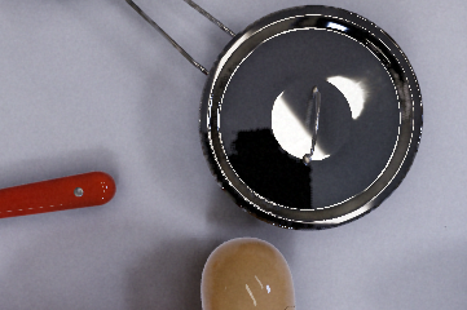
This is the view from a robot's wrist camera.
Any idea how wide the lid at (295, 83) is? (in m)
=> 0.099 m
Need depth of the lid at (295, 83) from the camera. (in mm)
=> 177 mm
